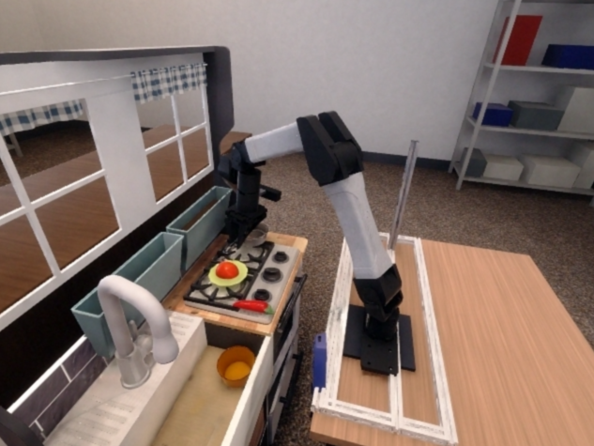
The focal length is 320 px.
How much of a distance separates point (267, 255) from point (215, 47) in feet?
1.753

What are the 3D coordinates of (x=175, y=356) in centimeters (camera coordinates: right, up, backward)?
(-17.7, -19.4, -46.2)

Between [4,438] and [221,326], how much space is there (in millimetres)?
377

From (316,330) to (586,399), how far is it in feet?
2.959

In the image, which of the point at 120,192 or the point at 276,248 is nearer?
the point at 120,192

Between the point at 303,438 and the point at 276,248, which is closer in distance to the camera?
the point at 276,248

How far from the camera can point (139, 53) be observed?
0.517m

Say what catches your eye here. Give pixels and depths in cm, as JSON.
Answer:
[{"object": "amber bowl", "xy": [230, 362], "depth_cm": 71.3}, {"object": "faucet", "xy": [116, 322], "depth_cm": 50.3}, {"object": "yellow-green plate", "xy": [216, 279], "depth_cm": 76.9}, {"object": "red pepper", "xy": [246, 304], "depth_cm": 70.7}, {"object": "oven door", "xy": [288, 364], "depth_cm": 103.2}]

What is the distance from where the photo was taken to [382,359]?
613 mm

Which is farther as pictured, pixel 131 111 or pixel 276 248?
pixel 276 248

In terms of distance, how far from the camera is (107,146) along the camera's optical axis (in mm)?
521

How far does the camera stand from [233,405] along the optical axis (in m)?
0.640

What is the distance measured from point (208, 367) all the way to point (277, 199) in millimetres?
446

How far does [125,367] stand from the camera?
54.3cm

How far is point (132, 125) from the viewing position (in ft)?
1.866

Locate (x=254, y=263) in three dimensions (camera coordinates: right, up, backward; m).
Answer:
(-0.115, -0.111, -0.868)

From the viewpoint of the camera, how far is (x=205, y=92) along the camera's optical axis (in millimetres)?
794

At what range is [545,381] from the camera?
0.612 metres
